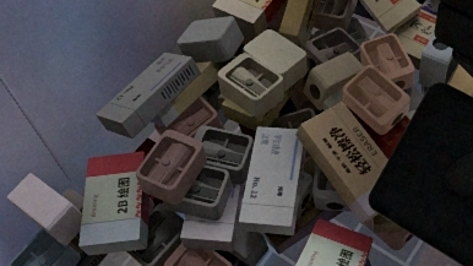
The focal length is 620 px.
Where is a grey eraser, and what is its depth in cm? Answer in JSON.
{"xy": [151, 96], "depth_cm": 29.2}
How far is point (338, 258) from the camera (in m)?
0.272
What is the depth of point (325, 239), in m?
0.280
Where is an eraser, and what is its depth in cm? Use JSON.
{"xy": [117, 189], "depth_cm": 28.3}
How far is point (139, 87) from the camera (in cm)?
30.2
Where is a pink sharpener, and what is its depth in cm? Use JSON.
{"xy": [184, 155], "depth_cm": 27.9}
